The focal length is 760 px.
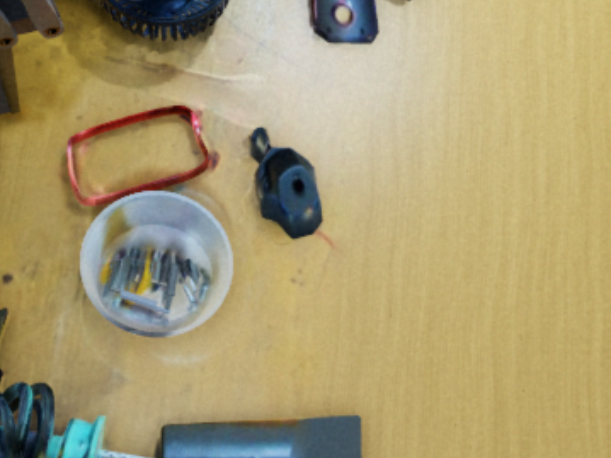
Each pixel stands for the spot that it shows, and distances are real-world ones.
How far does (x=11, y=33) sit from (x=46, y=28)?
0.014 m

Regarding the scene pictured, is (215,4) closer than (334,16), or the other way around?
(215,4)

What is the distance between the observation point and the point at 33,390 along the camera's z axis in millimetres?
308

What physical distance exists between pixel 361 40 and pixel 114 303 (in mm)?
202

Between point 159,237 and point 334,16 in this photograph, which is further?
point 334,16

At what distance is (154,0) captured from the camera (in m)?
0.414

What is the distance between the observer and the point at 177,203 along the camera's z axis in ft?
1.164

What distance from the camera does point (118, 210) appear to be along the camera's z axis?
347mm

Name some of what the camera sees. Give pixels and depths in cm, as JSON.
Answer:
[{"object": "translucent plastic cup", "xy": [152, 237], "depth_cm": 37.3}, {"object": "soldering iron", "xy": [4, 412], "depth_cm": 29.8}]

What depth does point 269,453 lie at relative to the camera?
0.345 m

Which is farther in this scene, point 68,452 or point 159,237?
point 159,237

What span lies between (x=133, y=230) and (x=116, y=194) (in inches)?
0.76

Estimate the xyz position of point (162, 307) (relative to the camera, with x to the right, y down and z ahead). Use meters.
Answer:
(-0.070, 0.038, 0.363)

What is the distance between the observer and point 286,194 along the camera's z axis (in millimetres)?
379

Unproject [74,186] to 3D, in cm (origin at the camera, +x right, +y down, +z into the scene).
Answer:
(-11.3, -2.0, 36.8)

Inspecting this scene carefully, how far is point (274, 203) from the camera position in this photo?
384mm

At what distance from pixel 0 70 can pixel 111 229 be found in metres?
0.084

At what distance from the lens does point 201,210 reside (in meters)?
0.351
